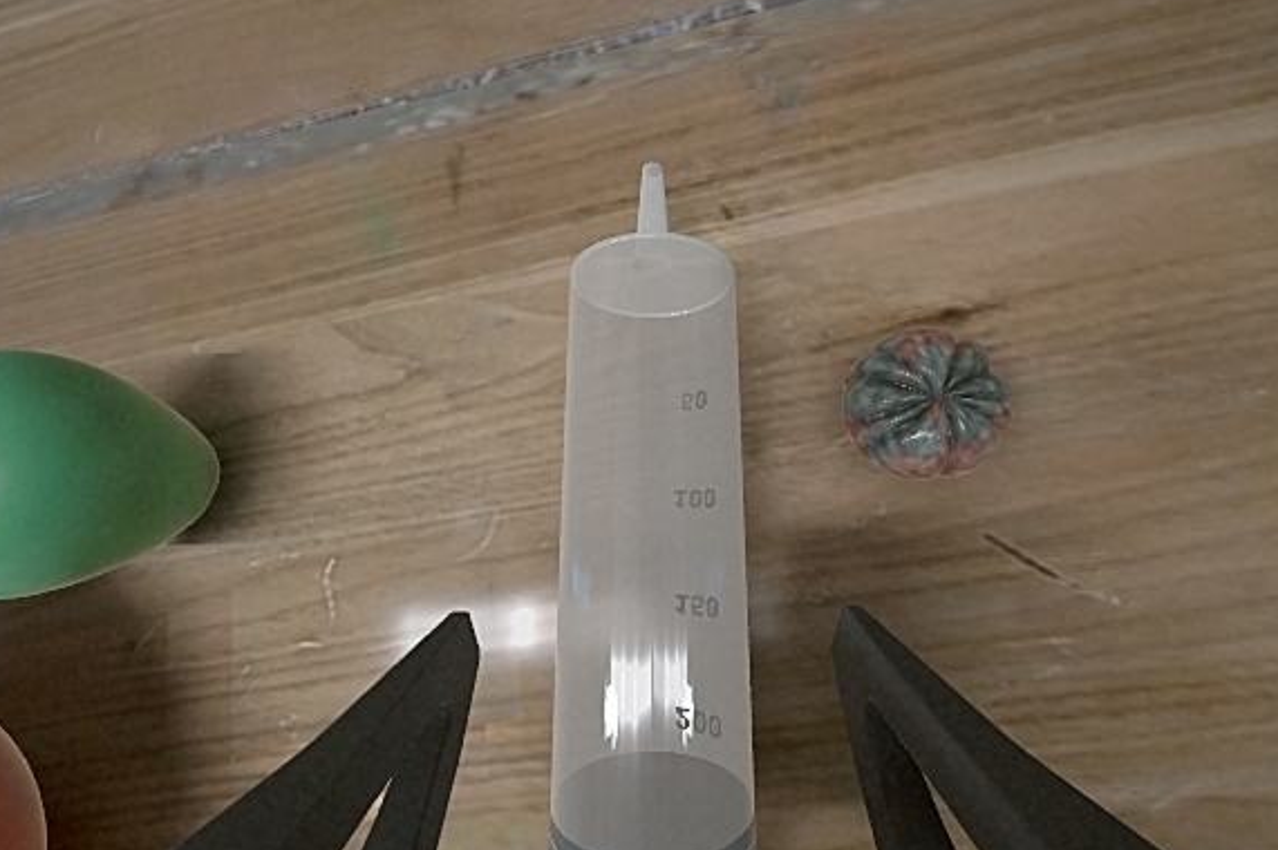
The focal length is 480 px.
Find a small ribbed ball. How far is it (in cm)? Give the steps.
Pixel: (952, 410)
Endpoints: (927, 329), (927, 478)
Size in the image = 478 − 329 = 149 px
Actual size ≈ 3.8 cm
Depth = focal length × actual size ÷ size in the image = 480 × 3.8 ÷ 149 = 12.2 cm
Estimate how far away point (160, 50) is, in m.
0.210
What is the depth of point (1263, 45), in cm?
14.8
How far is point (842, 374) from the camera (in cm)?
15.2
